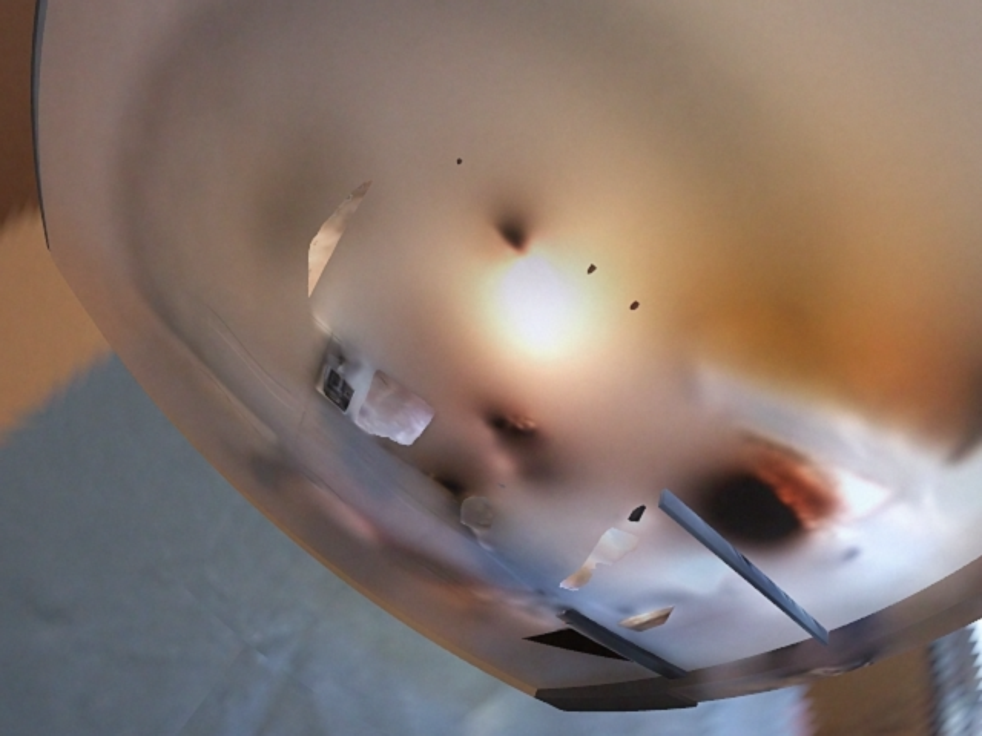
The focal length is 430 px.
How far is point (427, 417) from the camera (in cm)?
86.5
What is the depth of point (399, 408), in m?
0.878
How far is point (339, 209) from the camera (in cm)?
68.0
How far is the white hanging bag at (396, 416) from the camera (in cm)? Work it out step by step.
Physical span ~ 14.1 cm
Edges: (366, 395), (420, 433)
Span in pixels = sqrt((420 - 366)**2 + (433 - 395)**2) = 66 px
Distance from the camera = focal length * physical span / span in pixels = 430 * 14.1 / 66 = 91.9 cm
